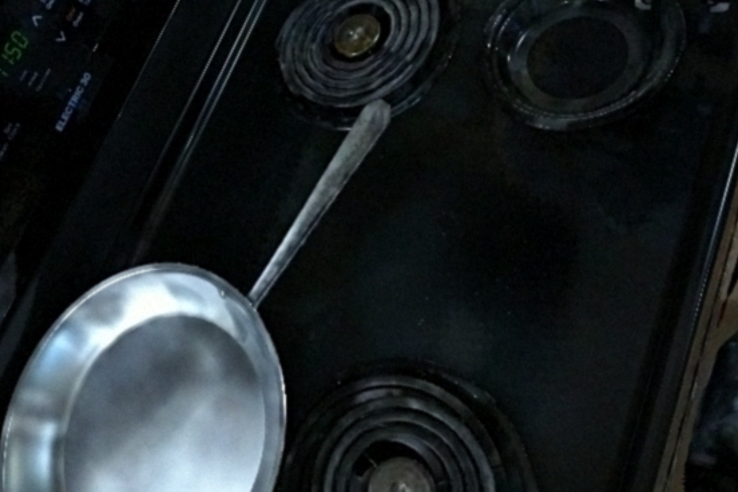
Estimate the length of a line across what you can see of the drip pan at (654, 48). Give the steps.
Real size ≈ 18.1 cm
Opposite edges: (488, 24), (670, 78)
Size in the image = √((670 - 488)² + (78 - 24)²) = 190 px
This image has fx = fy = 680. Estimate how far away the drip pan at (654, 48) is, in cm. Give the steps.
Depth = focal length · real size / size in the image = 680 · 18.1 / 190 = 64.8 cm
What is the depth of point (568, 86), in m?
0.664
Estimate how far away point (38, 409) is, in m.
0.705
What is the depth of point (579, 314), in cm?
55.3
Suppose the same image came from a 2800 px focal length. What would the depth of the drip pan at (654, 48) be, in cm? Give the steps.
Depth = focal length · real size / size in the image = 2800 · 18.1 / 190 = 266.7 cm
